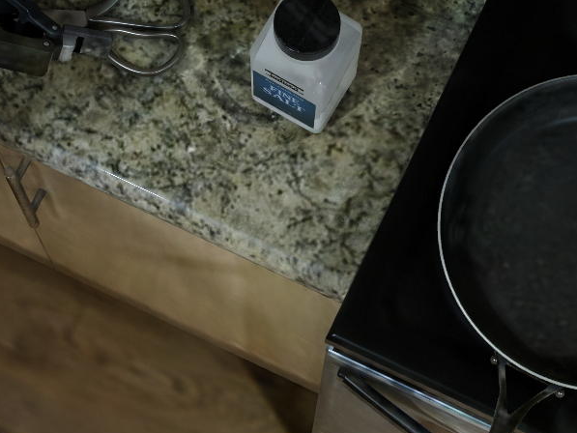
[INFO] depth to point (482, 418): 1.62 m
[INFO] depth of the white bottle at pixel (308, 22): 1.54 m
[INFO] d(point (180, 90), point (183, 69)): 0.02 m
[INFO] real distance the white bottle at pixel (308, 22) to point (389, 140): 0.19 m
[INFO] estimated 3D distance, point (352, 247) to point (482, 418): 0.19 m
[INFO] distance camera to point (180, 90): 1.70 m
[INFO] estimated depth of point (183, 69): 1.71 m
[INFO] point (389, 140) camera distance: 1.69 m
